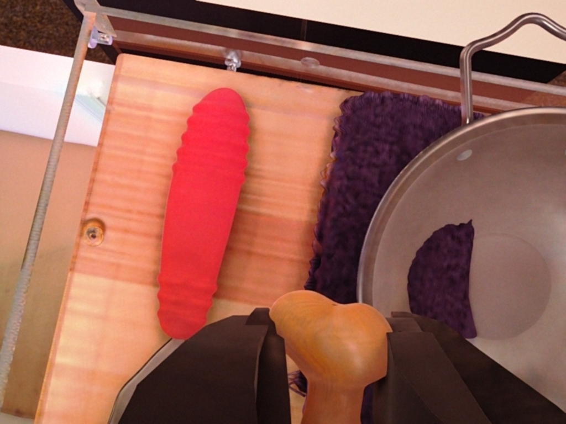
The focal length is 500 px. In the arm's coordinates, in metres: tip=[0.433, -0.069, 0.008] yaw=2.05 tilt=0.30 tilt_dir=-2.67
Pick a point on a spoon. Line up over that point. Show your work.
Spoon: pixel (187, 299)
Going straight down, the gripper lands at: (307, 329)
Error right in the picture: about -0.036 m
Error up in the picture: about 0.009 m
Picture right, in the arm's axes = (cos(yaw), sin(yaw)) = (cos(2.05), sin(2.05)) = (-0.461, 0.887)
Picture up, in the arm's axes = (-sin(yaw), cos(yaw)) = (-0.887, -0.461)
Move = error right * picture right + error up * picture up = -0.036 * (-0.461, 0.887) + 0.009 * (-0.887, -0.461) = (0.009, -0.036) m
New position = tip + move = (0.433, -0.069) + (0.009, -0.036) = (0.442, -0.105) m
Distance to move = sqrt(0.009^2 + (-0.036)^2) = 0.037 m
Lined up to begin with (within 0.02 m)? 0.037 >= 0.02, so no
